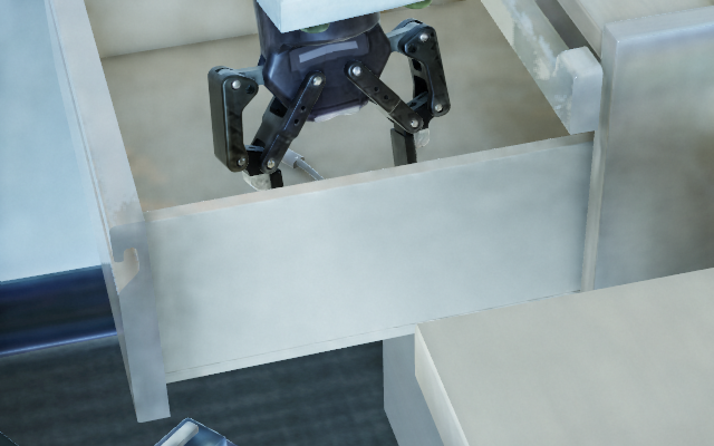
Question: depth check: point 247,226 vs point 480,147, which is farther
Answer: point 480,147

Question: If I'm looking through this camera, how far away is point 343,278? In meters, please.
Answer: 0.907m

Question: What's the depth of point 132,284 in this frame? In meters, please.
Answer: 0.848m

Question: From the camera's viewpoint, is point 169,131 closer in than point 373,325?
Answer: no

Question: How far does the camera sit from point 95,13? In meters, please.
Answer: 1.157m

